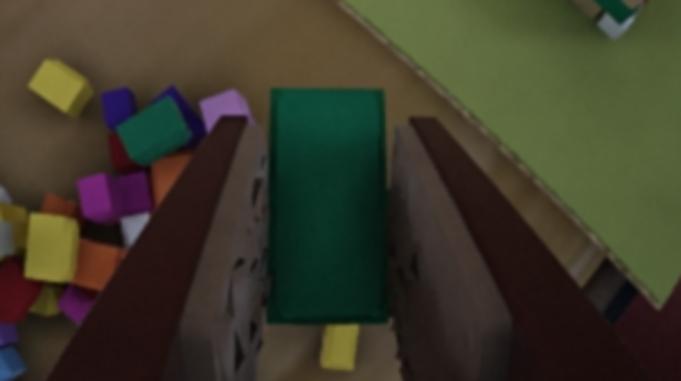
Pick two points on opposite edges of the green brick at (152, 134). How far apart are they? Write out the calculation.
True size ≈ 1.7 cm
Opposite edges: (126, 150), (182, 116)
Size in the image = sqrt((182 - 126)^2 + (150 - 116)^2) = 66 px
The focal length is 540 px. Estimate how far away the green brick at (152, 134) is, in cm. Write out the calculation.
Distance from the camera = focal length * true size / size in the image = 540 * 1.7 / 66 = 13.9 cm
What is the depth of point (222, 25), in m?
0.159
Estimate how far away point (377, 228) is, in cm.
6.7
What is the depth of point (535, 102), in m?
0.153
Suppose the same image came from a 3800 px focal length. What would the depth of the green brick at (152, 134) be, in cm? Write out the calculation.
Distance from the camera = focal length * true size / size in the image = 3800 * 1.7 / 66 = 97.9 cm
